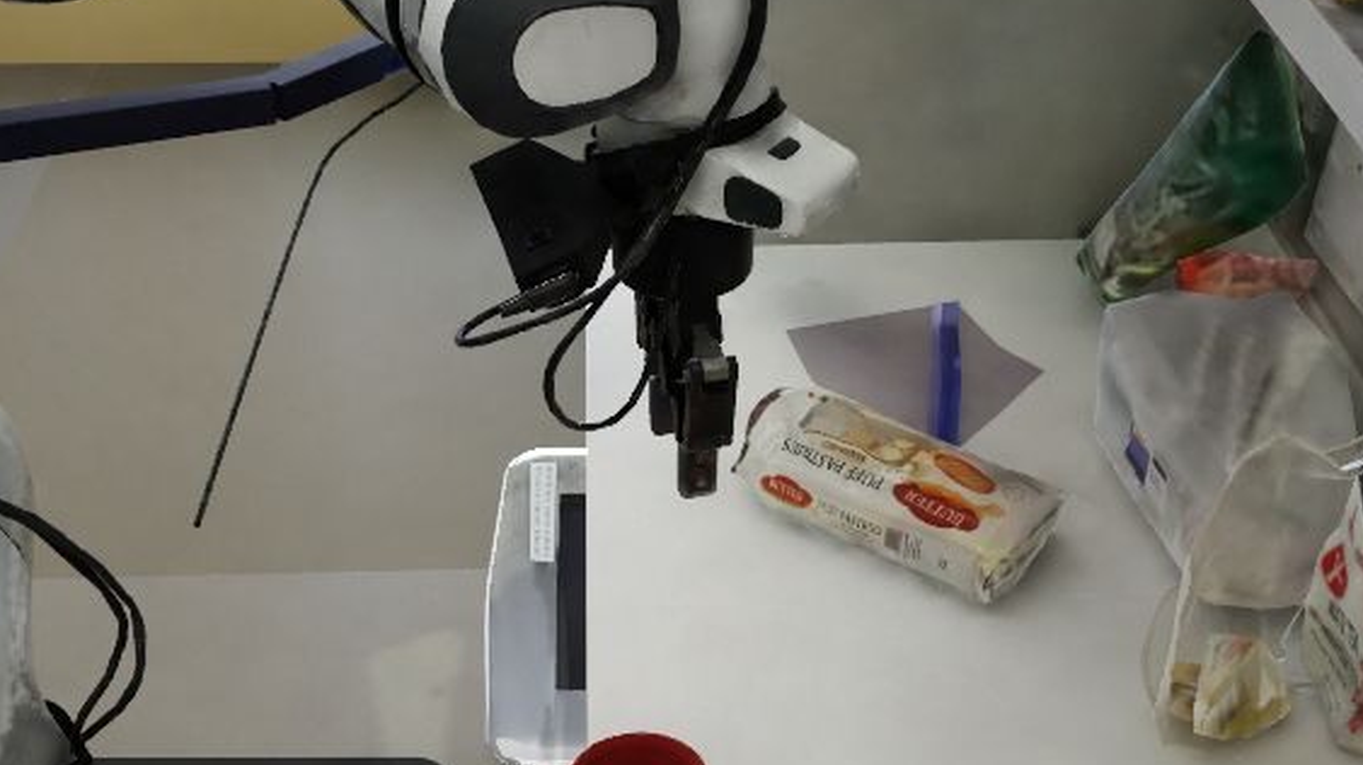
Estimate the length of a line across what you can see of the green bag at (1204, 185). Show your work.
Physical span ≈ 12.1 cm
Edges: (1159, 149), (1257, 227)
Span in pixels = √((1257 - 1159)² + (227 - 149)²) = 125 px
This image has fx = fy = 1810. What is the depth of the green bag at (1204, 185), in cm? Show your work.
Depth = focal length · physical span / span in pixels = 1810 · 12.1 / 125 = 175.2 cm
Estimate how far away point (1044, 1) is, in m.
1.75
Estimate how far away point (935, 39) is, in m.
1.76
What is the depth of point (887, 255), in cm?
187.5
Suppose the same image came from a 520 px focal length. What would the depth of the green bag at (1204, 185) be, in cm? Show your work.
Depth = focal length · physical span / span in pixels = 520 · 12.1 / 125 = 50.3 cm
